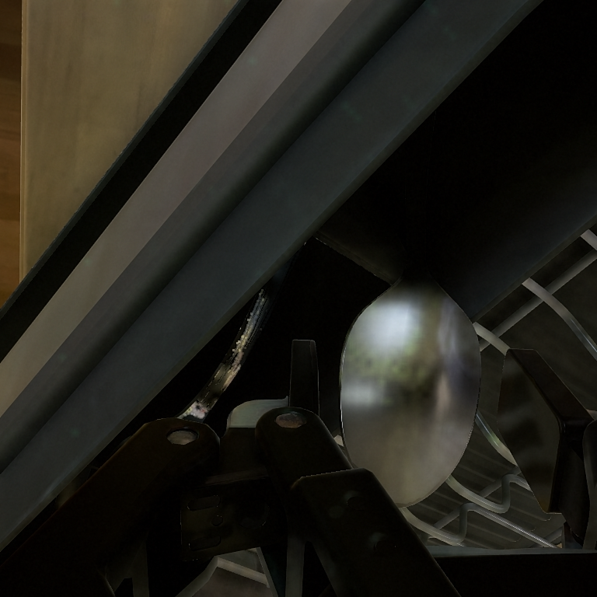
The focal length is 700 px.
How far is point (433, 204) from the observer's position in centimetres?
19.0

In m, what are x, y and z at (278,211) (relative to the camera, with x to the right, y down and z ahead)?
(-0.004, -0.019, 0.154)

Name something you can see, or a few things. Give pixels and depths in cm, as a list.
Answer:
- spoon [389,381]: 15.6 cm

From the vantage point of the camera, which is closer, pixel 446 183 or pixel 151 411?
pixel 446 183

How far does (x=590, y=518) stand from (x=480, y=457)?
29.8cm

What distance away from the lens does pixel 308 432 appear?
0.385ft

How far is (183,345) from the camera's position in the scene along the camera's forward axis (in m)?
0.160

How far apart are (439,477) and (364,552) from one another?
0.083 metres

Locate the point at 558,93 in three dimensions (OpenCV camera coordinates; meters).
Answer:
(0.064, -0.051, 0.173)

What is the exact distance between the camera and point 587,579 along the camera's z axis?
0.091 m

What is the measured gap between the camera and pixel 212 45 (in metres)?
0.221

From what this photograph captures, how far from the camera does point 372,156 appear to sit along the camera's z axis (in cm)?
13.3

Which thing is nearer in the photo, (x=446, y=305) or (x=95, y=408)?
(x=446, y=305)

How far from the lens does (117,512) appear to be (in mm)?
95

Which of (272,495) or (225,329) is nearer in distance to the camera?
(272,495)

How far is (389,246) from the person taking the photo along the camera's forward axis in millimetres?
183

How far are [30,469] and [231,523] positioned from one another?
0.112 m
